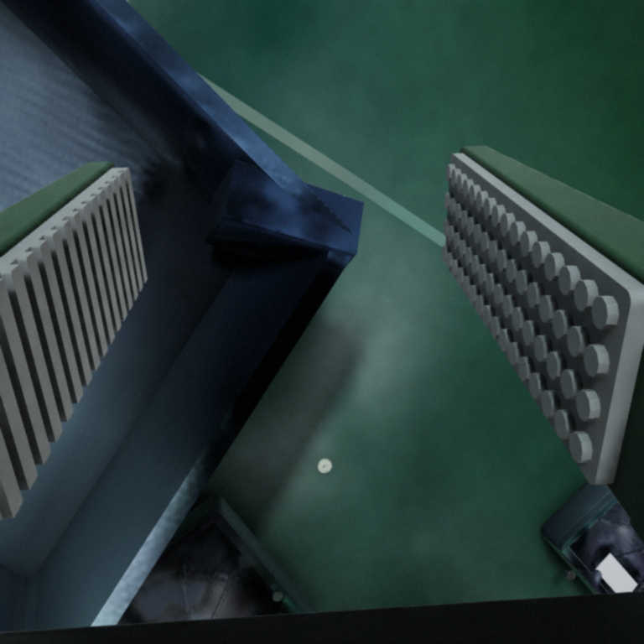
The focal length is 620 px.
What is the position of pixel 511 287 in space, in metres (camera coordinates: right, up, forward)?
(0.026, 0.005, 0.085)

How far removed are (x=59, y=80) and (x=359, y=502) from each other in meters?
0.238

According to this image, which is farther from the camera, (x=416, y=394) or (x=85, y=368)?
(x=416, y=394)

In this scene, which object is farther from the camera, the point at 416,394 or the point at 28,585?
the point at 416,394

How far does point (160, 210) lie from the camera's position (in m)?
0.225

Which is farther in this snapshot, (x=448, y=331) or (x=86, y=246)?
(x=448, y=331)

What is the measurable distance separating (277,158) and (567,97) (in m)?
0.191

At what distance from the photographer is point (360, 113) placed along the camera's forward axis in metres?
0.298

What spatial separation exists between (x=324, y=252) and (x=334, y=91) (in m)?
0.122

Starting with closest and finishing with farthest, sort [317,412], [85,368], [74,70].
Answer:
1. [85,368]
2. [74,70]
3. [317,412]

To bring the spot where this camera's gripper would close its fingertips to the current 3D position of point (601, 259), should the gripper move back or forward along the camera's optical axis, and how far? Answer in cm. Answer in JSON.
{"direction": "back", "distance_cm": 5.9}

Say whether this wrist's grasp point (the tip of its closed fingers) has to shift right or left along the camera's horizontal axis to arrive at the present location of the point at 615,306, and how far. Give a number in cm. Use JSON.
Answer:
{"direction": "right", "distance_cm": 3.3}

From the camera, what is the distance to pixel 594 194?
1.072 ft

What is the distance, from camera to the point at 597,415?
0.061 m

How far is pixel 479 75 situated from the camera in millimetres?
307

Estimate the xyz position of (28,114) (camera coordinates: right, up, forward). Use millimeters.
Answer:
(-100, 71, 212)

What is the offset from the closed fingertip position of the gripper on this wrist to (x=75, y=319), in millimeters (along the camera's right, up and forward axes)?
(-27, -21, -39)

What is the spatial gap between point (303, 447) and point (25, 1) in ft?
0.726

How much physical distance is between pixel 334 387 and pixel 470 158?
0.710 ft

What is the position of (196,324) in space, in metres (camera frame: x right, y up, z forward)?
(-0.047, -0.001, 0.231)

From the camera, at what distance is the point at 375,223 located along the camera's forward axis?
0.307 m

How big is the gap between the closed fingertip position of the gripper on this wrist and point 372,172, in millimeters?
193

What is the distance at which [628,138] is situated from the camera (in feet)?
1.070

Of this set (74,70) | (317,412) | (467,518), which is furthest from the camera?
(467,518)

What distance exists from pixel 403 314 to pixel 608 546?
0.168 meters

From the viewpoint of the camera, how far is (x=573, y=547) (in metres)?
0.331

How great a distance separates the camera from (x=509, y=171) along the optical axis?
95mm
